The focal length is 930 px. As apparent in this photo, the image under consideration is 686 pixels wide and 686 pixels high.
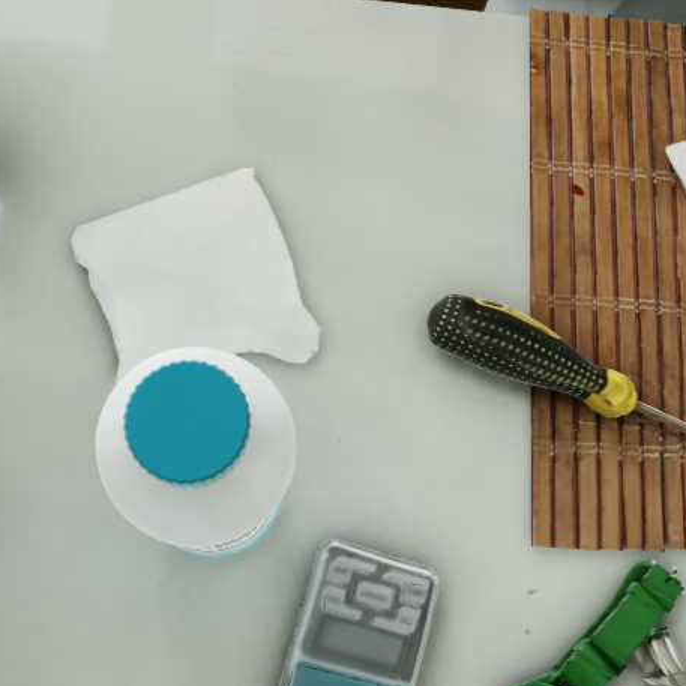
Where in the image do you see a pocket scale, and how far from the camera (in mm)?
(377, 646), 451 mm

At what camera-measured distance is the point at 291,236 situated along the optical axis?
50.8cm

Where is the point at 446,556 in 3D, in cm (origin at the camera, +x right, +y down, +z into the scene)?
(5.4, 11.0, 48.2)

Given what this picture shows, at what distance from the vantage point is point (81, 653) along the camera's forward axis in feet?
1.495

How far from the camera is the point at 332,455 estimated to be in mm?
487

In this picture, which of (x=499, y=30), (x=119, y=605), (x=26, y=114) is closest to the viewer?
(x=119, y=605)

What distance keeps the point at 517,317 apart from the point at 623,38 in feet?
0.668

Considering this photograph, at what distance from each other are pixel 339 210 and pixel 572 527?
21.1cm

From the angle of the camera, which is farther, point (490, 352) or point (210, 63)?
point (210, 63)

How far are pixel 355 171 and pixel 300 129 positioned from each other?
0.039 metres

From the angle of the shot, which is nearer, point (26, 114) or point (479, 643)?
point (479, 643)

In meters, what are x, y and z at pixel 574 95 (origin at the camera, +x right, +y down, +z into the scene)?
(0.137, -0.146, 0.541)

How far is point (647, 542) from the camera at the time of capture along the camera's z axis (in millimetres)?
492

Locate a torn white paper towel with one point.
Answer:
[222,266]

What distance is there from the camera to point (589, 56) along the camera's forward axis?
1.797 ft

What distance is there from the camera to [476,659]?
1.554 feet

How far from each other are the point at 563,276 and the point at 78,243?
263 mm

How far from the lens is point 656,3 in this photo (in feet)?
3.570

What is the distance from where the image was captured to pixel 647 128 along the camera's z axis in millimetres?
542
